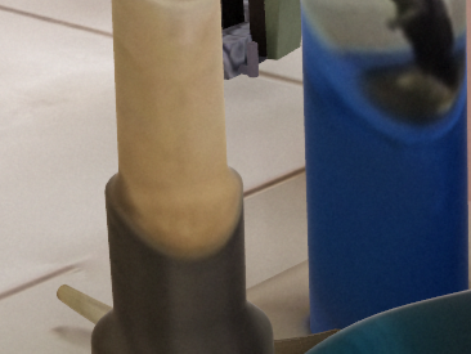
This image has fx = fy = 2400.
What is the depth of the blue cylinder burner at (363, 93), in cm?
72.1
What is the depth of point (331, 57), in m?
0.708
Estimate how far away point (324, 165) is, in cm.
72.1
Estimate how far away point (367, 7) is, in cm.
69.8
